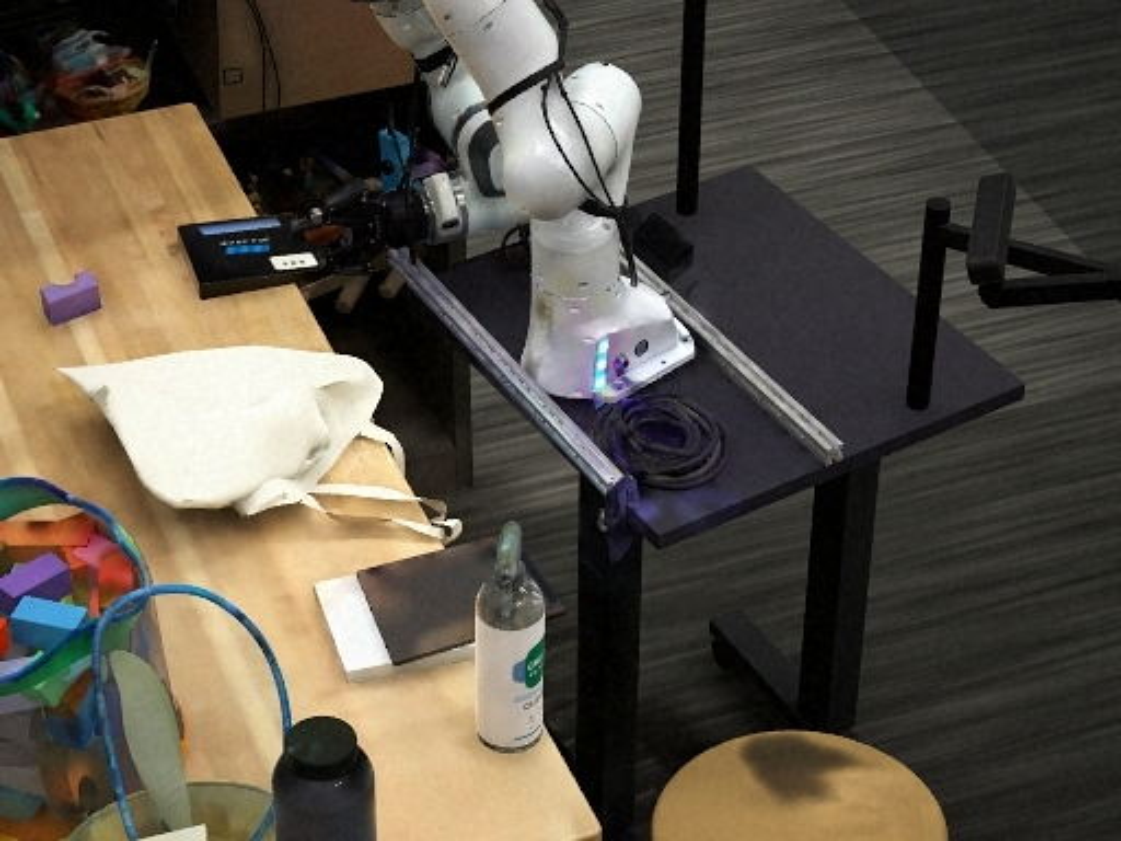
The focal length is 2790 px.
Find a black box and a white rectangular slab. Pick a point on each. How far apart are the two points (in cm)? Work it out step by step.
Black box: at (215, 261), depth ≈ 354.4 cm
White rectangular slab: at (355, 623), depth ≈ 300.6 cm
Offset in the image plane ≈ 47.2 cm
Depth offset = 354.4 - 300.6 = 53.8 cm
Straight-line distance = √(offset in the image plane² + depth offset²) = √(47.2² + 53.8²) = 71.6 cm
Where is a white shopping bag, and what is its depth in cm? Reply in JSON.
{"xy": [233, 447], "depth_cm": 314.0}
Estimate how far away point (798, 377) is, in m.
3.543
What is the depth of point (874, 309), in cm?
365.8
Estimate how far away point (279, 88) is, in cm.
428.2
